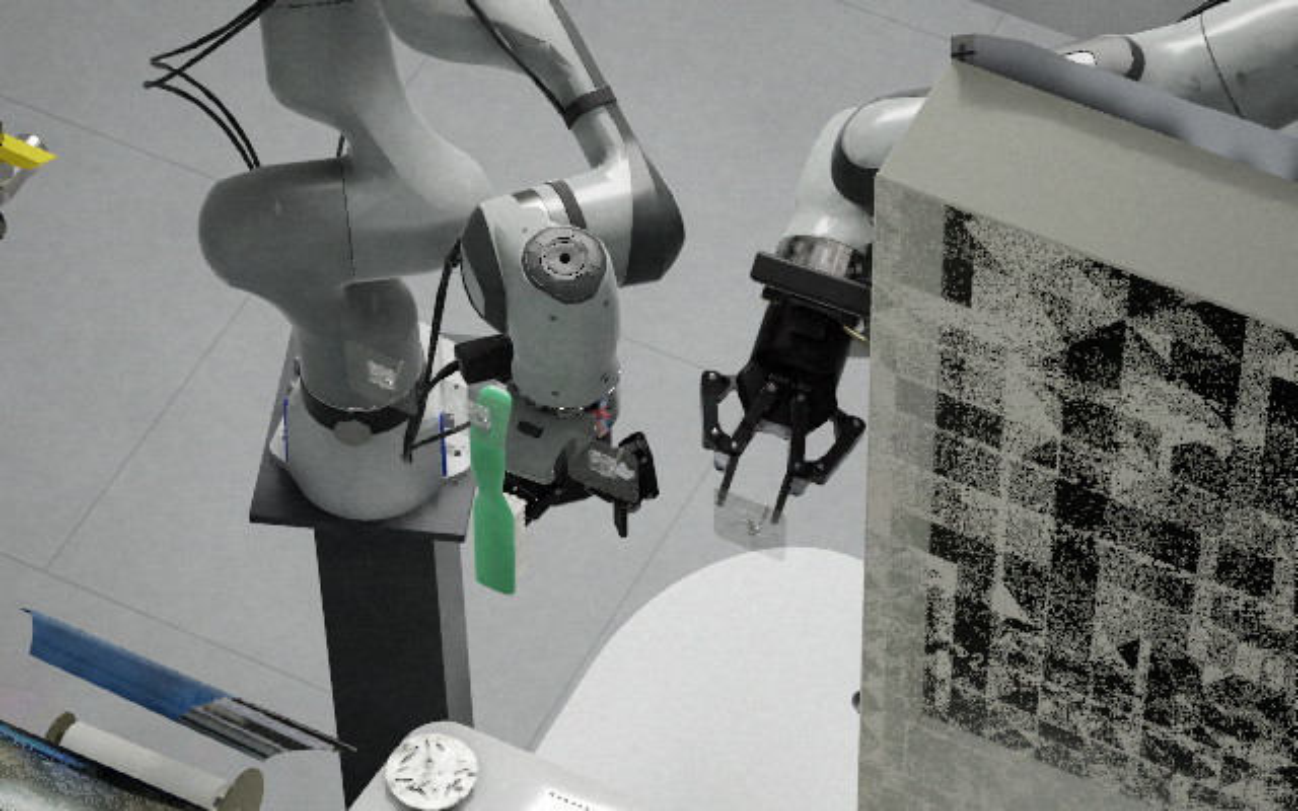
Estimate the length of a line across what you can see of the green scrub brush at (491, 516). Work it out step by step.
True size ≈ 4.3 cm
Edges: (472, 517), (524, 515)
Size in the image = √((524 − 472)² + (517 − 515)²) = 52 px
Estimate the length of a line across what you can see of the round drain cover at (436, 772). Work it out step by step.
True size ≈ 8.3 cm
Edges: (385, 772), (478, 772)
Size in the image = 478 − 385 = 93 px
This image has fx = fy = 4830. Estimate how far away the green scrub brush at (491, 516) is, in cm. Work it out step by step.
Distance = focal length × true size ÷ size in the image = 4830 × 4.3 ÷ 52 = 399.4 cm
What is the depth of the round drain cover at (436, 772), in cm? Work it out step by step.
Distance = focal length × true size ÷ size in the image = 4830 × 8.3 ÷ 93 = 431.1 cm
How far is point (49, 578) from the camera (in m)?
5.422
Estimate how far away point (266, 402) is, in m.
5.579
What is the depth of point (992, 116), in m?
3.262
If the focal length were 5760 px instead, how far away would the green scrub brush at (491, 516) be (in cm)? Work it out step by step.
Distance = focal length × true size ÷ size in the image = 5760 × 4.3 ÷ 52 = 476.3 cm
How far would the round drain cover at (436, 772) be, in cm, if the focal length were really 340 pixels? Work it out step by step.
Distance = focal length × true size ÷ size in the image = 340 × 8.3 ÷ 93 = 30.3 cm
